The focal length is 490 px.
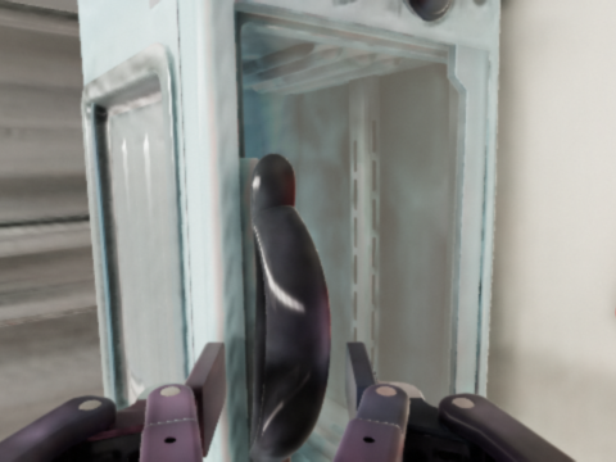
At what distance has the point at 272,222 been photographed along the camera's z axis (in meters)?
0.17

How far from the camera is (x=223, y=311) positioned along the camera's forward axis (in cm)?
18.5

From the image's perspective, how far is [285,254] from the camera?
16.9cm

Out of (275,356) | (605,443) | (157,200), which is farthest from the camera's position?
(605,443)

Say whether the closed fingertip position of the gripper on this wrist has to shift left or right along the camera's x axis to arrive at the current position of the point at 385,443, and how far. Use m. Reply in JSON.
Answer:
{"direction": "right", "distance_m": 0.024}

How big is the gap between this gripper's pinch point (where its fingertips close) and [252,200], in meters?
0.06

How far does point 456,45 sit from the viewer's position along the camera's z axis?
24.3cm

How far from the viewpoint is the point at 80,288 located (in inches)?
73.04

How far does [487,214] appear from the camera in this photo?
0.891 ft

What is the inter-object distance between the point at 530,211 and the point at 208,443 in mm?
232

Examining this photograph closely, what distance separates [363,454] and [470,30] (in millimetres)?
224

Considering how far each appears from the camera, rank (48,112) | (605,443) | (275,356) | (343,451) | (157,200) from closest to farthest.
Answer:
1. (343,451)
2. (275,356)
3. (157,200)
4. (605,443)
5. (48,112)

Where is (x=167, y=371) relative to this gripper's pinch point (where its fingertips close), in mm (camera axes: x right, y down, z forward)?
(-66, 25, 82)

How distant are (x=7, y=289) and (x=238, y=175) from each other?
6.064ft

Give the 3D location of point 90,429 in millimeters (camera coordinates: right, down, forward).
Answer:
(-51, 47, 115)

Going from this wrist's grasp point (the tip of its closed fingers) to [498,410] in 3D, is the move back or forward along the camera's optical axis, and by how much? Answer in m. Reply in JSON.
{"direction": "back", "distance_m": 0.057}

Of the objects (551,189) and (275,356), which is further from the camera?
(551,189)

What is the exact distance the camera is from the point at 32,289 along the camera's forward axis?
5.819 feet

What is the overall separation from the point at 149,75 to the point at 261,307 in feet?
0.36

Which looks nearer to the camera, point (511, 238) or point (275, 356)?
point (275, 356)

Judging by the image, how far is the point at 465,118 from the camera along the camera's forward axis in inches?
10.01

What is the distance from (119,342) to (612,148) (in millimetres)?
313

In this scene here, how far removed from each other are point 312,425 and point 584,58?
23.2cm

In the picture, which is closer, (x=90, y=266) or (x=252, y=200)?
(x=252, y=200)

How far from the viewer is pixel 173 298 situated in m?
0.20

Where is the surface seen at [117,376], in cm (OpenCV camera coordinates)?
(-12.7, 9.7, 32.8)

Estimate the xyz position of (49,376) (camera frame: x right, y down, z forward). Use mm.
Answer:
(-952, 536, 1807)
